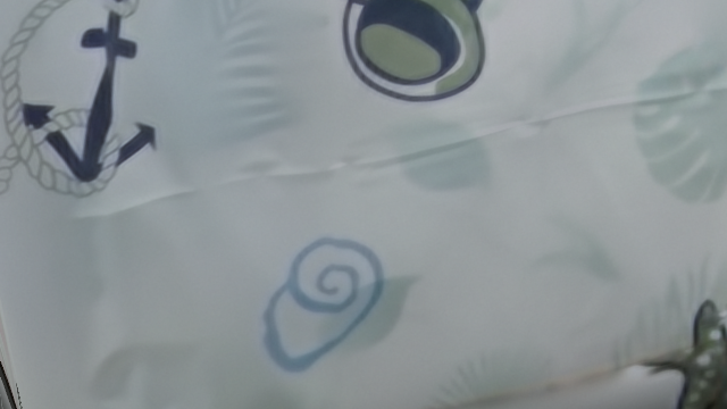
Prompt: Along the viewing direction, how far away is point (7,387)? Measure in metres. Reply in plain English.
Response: I'd say 2.3m.

